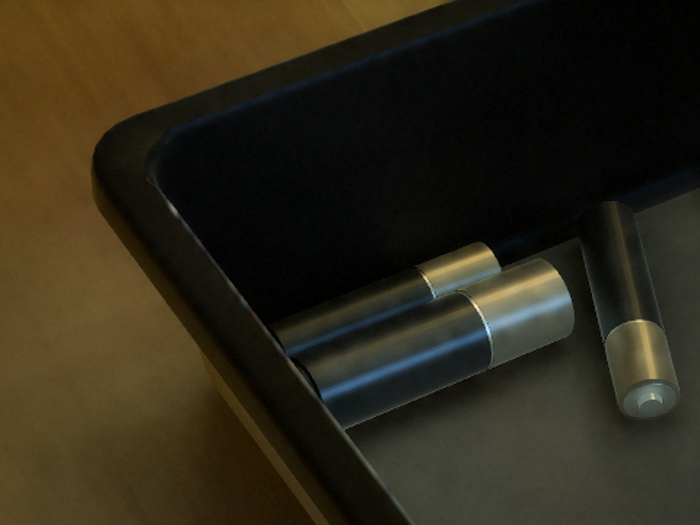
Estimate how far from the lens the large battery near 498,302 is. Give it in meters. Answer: 0.475 m.
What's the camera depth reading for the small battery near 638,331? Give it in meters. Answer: Approximately 0.476 m.
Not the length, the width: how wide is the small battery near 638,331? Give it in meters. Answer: About 0.010 m, judging by the image.
